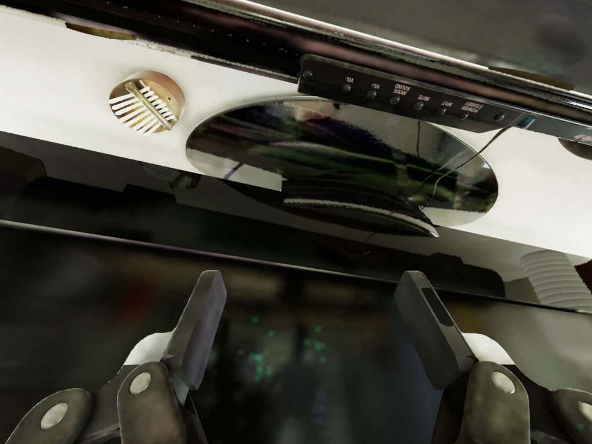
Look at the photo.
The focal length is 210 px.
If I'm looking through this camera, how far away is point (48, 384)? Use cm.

11.9 cm from the camera.

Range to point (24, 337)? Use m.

It's about 0.126 m away.

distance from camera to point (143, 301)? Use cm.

Its depth is about 15.0 cm.

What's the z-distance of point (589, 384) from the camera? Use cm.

Looks like 20.1 cm.

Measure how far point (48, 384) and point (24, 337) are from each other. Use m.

Straight line: 0.034 m.

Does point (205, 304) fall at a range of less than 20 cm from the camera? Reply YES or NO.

YES.

